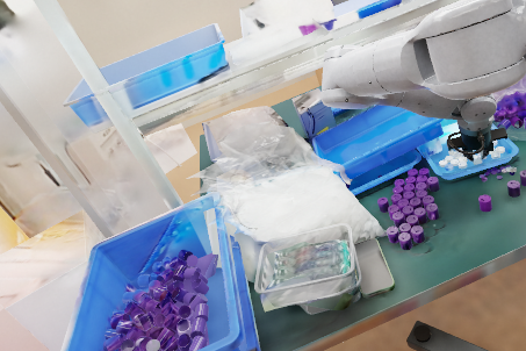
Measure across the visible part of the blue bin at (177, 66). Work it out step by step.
Actual span ≈ 37.5 cm
Edges: (73, 111), (223, 49)
Span in pixels = √((223 − 73)² + (111 − 49)²) = 162 px
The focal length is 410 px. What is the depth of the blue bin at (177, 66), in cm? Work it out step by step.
Distance = focal length × actual span ÷ span in pixels = 410 × 37.5 ÷ 162 = 94.9 cm
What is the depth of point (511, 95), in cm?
120.3
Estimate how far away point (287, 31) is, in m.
1.087
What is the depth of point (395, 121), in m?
1.300
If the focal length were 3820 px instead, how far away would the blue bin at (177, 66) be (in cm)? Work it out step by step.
Distance = focal length × actual span ÷ span in pixels = 3820 × 37.5 ÷ 162 = 884.3 cm
